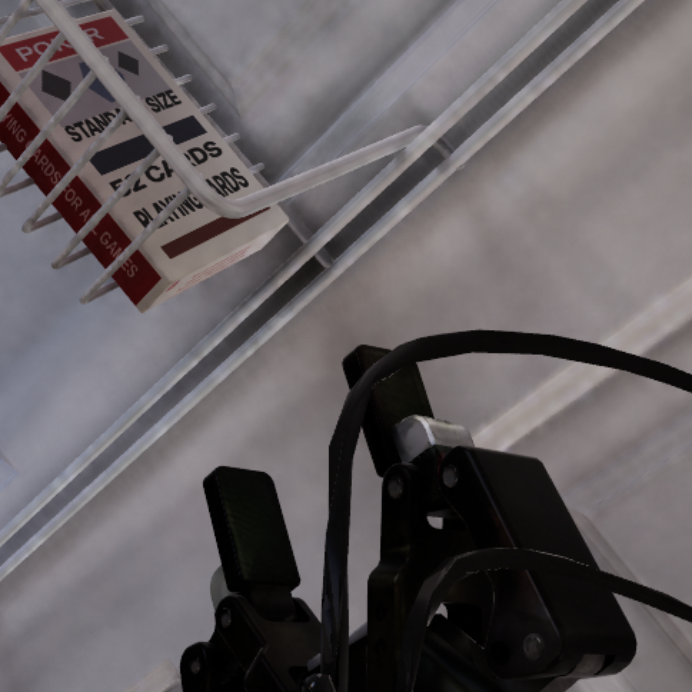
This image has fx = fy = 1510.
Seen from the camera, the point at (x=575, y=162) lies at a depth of 18.3 inches.
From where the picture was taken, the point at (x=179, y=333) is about 22.2 inches away.
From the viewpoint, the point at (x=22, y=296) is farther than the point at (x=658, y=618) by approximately 3.1 inches.
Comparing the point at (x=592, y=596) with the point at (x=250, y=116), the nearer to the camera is the point at (x=592, y=596).
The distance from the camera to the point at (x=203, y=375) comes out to 22.3 inches.
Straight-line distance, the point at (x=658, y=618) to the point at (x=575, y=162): 6.4 inches.
